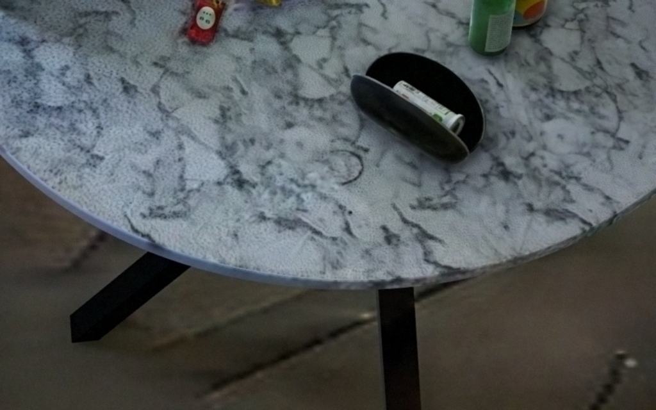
Q1. What's the depth to the black glasses case at (385, 67)?
A1. Around 2.14 metres.

Q2. How far does the green bottle at (493, 18) sit from the black glasses case at (385, 67)?
A2. Around 0.14 metres, point to point.

Q3. Find the real distance, not the image one, between the point at (514, 31) and the small red wrapper at (206, 10).
A3. approx 0.37 metres

Q4. Estimate the camera's range to the green bottle at (493, 18).
A4. That's 2.12 metres.

Q5. Give me the range from the camera to the small red wrapper at (206, 10).
A5. Depth: 2.20 metres.

Q6. What's the straight distance from the point at (95, 161) over to the point at (442, 110)?
A6. Straight line: 0.39 metres.

Q7. I'm checking: the point at (95, 161) further than 4 metres from the camera?
A7. No.

Q8. Need depth of the point at (426, 50) from the camera.
A8. Somewhere near 2.18 metres.

